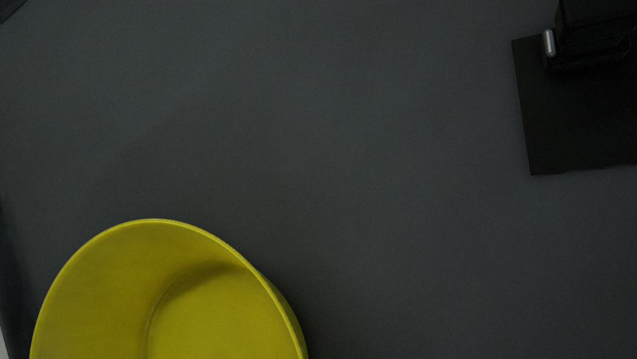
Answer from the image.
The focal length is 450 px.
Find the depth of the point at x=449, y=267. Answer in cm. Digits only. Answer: 23.7
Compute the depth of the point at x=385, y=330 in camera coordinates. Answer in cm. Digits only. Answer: 24.8
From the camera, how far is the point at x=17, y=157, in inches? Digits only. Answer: 14.6
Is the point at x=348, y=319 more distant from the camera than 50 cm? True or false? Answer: false
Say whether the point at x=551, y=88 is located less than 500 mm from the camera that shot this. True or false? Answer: true
